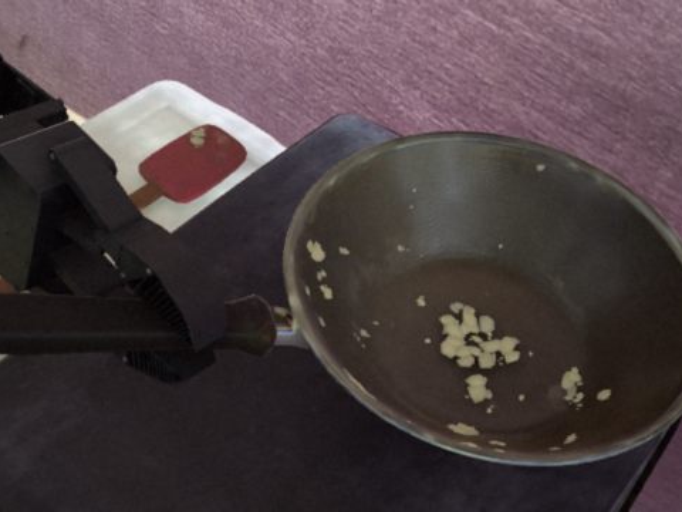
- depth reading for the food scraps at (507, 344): 677mm
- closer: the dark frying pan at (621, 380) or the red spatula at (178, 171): The dark frying pan
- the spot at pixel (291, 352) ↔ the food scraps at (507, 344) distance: 137mm
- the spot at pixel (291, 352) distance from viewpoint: 704mm
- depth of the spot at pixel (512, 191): 721mm
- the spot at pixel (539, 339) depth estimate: 687mm
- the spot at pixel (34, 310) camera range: 533mm
